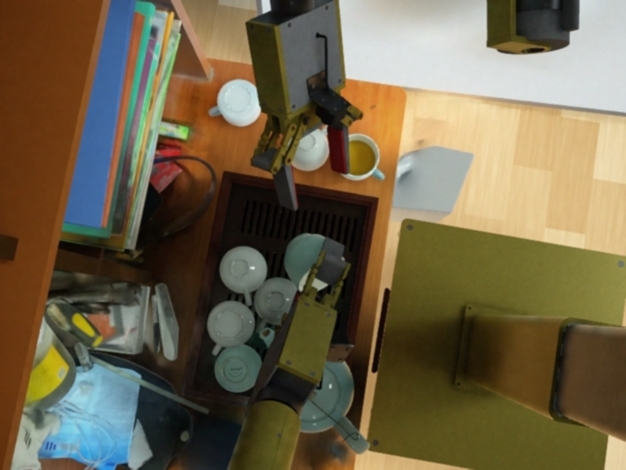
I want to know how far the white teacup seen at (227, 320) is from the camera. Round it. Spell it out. Ninety centimetres.
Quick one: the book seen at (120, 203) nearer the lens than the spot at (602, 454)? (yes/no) Yes.
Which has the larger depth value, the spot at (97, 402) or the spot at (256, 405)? The spot at (97, 402).
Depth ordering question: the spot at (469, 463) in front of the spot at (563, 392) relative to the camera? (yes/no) No.
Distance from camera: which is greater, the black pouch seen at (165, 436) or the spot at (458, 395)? The spot at (458, 395).
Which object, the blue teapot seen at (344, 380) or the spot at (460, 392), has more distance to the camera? The spot at (460, 392).
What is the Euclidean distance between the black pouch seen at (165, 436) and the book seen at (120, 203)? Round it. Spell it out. Thirty-six centimetres.
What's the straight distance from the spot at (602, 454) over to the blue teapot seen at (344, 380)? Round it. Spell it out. Eighty-seven centimetres.
